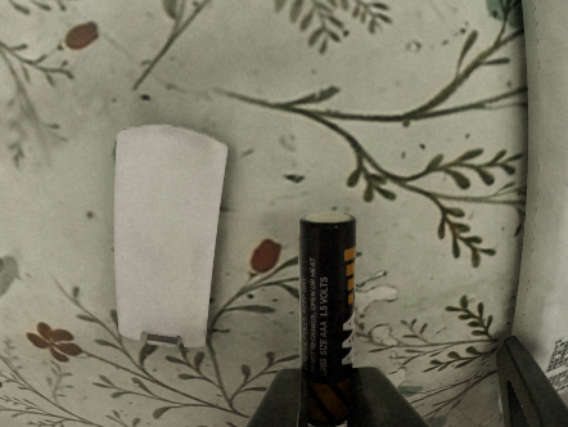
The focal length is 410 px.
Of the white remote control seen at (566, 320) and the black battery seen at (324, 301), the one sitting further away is the white remote control.
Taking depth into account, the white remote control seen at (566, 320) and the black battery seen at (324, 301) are 9.0cm apart.
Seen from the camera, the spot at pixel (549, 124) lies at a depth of 8.2cm.
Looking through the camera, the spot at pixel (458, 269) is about 11.6cm away.
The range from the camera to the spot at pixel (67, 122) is 8.7cm.
